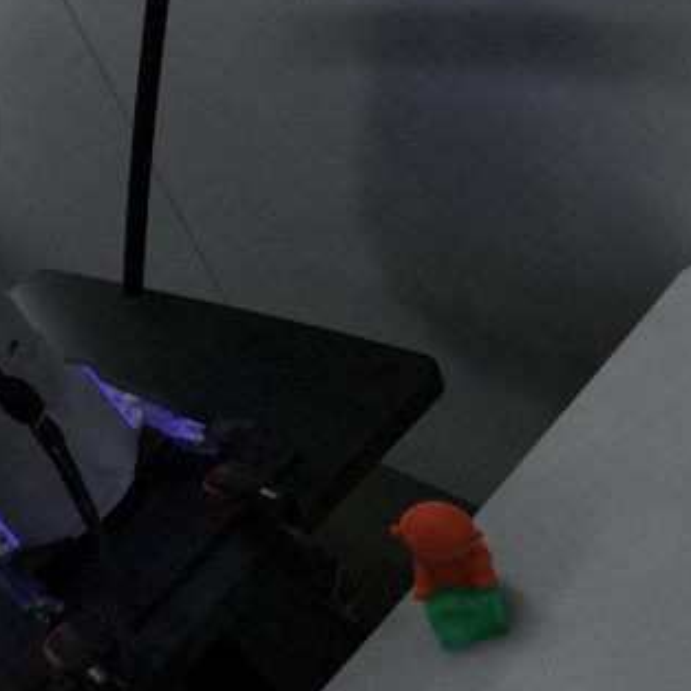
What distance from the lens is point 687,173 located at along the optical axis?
827 mm

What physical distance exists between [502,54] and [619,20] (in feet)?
0.55

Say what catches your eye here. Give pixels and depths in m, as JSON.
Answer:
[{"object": "orange toy", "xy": [451, 564], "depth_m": 0.556}]

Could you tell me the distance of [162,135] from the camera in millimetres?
1596

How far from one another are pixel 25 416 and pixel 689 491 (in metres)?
0.52

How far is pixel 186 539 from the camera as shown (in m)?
0.63

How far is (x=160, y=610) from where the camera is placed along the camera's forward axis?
1.958ft

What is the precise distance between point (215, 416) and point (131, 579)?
0.20 meters

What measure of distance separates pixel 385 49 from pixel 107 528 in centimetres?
70.0

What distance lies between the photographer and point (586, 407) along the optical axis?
2.481ft

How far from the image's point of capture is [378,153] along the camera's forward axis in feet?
3.89

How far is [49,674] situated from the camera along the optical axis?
0.57 meters

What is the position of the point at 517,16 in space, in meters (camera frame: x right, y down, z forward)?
(0.184, -0.375, 0.856)

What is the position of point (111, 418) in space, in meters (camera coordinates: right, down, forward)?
(-0.201, 0.058, 0.683)

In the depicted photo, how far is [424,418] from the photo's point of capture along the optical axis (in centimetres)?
160.9
